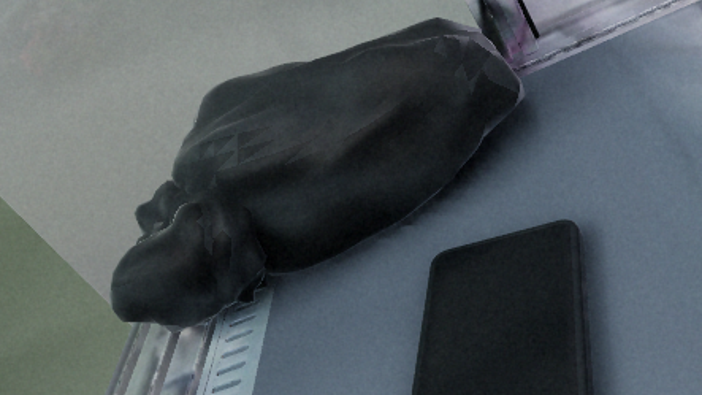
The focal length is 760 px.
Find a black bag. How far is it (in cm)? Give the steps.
Location: (316, 141)
Edge pixels: (127, 250), (497, 51)
Size in the image = √((497 − 127)² + (250 − 51)²) = 420 px
Actual size ≈ 23.7 cm
Depth = focal length × actual size / size in the image = 760 × 23.7 / 420 = 42.9 cm
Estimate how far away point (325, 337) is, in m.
0.400
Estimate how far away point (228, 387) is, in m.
0.411
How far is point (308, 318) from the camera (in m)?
0.419
